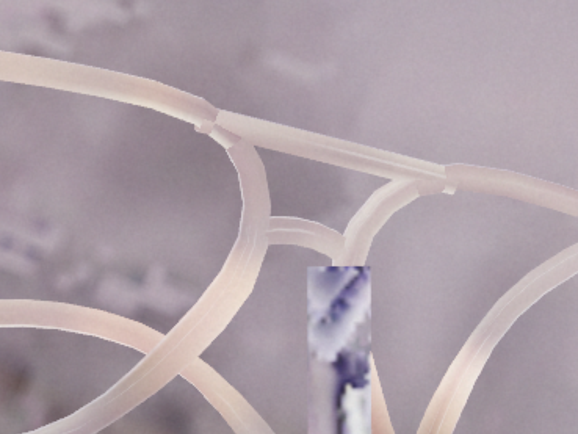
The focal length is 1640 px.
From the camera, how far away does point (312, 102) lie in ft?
0.81

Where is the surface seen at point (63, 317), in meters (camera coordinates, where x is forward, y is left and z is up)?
(0.217, 0.030, -0.013)

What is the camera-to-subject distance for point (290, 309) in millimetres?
240

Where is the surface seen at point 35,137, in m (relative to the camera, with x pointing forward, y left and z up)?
(0.244, 0.037, 0.012)

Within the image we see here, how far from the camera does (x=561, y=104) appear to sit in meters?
0.25

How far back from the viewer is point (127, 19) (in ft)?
0.82

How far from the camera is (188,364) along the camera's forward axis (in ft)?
0.68

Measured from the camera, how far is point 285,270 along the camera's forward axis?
0.792ft

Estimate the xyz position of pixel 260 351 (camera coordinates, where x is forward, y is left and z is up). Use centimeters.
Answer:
(23.9, 0.4, -2.0)

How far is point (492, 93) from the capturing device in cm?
25.1

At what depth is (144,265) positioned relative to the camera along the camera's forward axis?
0.24 m

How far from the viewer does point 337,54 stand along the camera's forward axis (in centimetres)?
25.0
